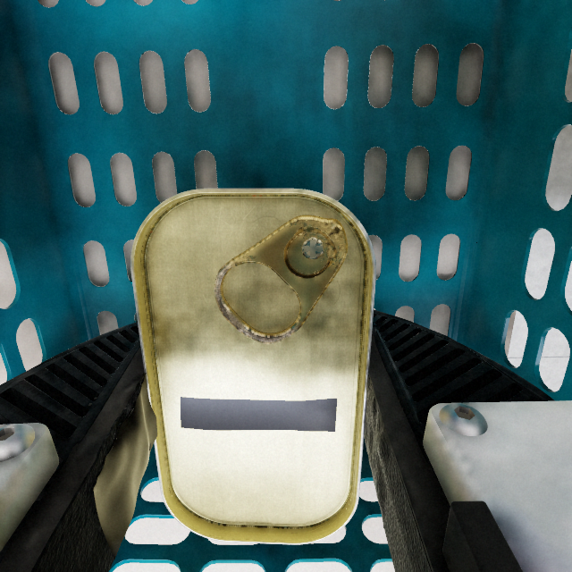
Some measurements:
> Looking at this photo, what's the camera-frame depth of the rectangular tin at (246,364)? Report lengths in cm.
Approximately 9.2 cm.
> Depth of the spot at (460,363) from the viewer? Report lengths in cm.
Approximately 9.0 cm.
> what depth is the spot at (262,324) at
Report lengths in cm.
Approximately 8.9 cm.
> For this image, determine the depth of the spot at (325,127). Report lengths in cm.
Approximately 15.3 cm.
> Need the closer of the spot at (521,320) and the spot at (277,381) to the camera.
The spot at (277,381).
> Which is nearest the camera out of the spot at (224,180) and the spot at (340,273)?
The spot at (340,273).
